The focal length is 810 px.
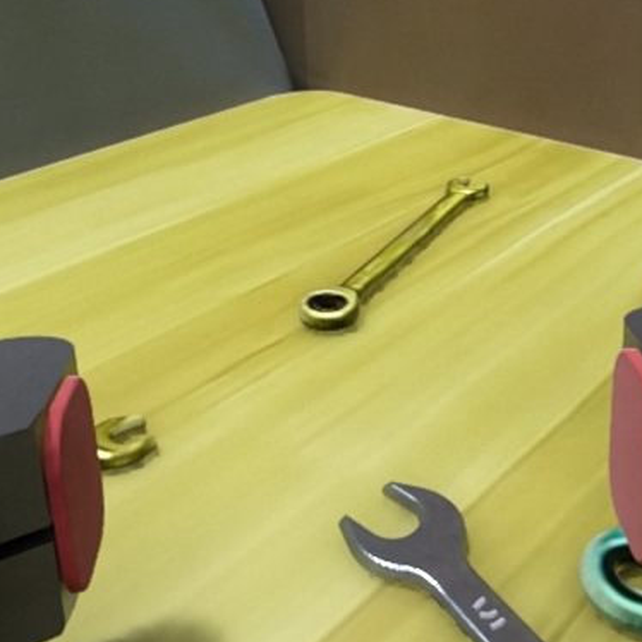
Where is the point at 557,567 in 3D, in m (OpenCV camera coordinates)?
(0.059, 0.062, 0.206)

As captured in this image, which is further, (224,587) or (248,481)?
(248,481)

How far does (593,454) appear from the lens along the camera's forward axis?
0.241 metres

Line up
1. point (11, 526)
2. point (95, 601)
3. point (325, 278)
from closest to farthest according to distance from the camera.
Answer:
point (11, 526)
point (95, 601)
point (325, 278)

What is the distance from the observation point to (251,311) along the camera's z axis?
12.81 inches

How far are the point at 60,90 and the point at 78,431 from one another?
1.310 feet

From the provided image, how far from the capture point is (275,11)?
0.590 m

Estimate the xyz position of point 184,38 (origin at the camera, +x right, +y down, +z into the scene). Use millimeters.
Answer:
(-92, -191, 542)

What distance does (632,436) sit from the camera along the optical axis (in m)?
0.143

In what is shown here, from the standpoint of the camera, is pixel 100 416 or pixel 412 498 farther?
pixel 100 416

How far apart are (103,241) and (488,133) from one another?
9.85 inches

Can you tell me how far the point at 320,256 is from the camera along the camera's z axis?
36.5 centimetres

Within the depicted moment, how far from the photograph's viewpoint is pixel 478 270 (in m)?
0.345

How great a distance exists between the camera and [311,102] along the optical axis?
0.584m

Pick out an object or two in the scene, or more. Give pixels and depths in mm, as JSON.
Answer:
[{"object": "gold ratcheting wrench", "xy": [112, 452], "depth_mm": 245}, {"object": "dark grey open-end wrench", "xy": [433, 567], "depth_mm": 201}]

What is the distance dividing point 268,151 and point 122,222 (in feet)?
0.393

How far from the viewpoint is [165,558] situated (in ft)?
0.708

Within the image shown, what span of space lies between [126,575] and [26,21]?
1.200ft
